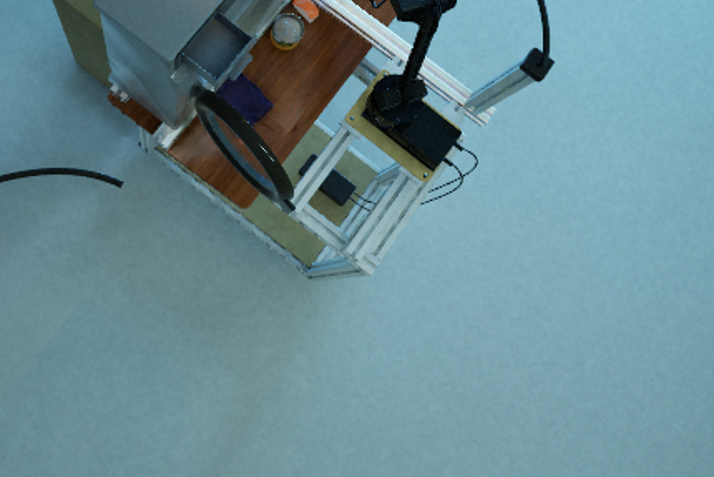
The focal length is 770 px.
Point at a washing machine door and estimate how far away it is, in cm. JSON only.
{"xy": [241, 147], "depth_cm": 139.6}
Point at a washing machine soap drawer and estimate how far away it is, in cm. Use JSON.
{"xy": [205, 54], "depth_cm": 119.7}
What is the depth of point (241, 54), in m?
1.163
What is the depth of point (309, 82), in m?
1.652
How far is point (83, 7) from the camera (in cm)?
176.1
